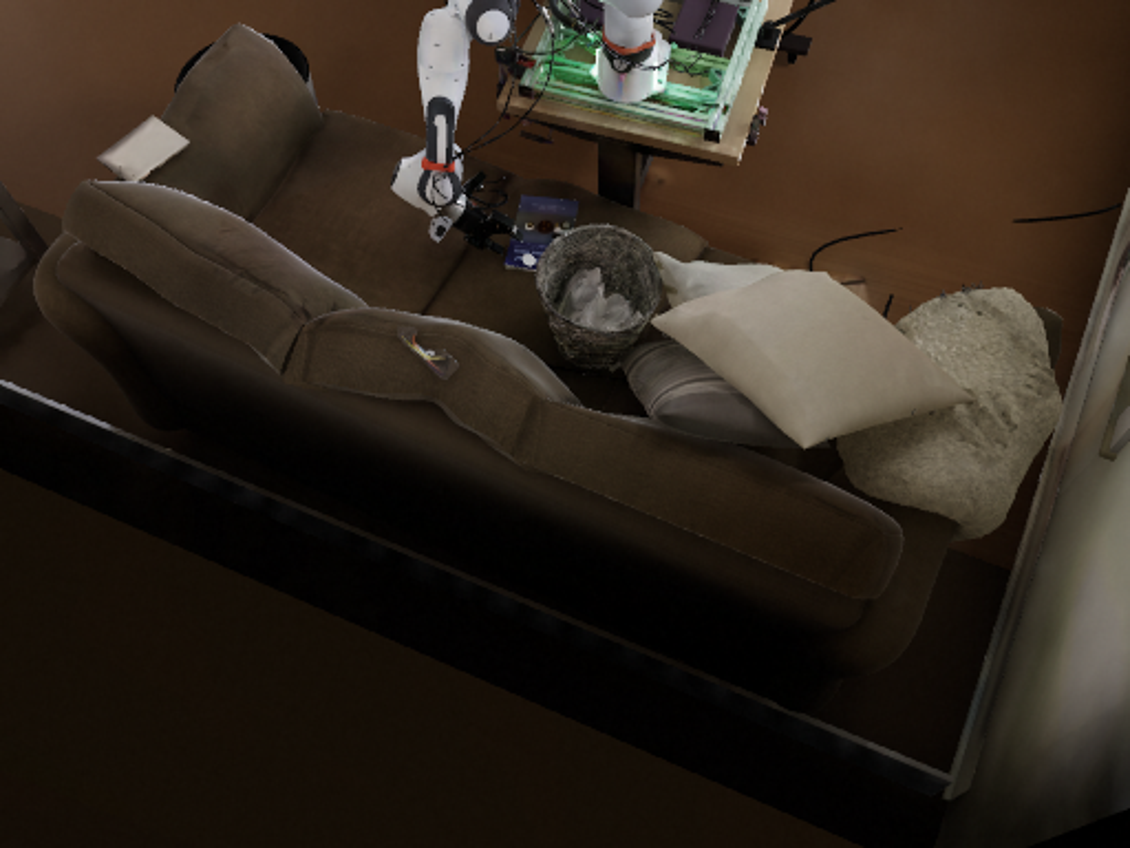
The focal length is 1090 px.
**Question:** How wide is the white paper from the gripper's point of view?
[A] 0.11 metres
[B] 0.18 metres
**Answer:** B

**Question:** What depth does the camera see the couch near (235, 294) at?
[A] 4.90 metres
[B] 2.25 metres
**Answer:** B

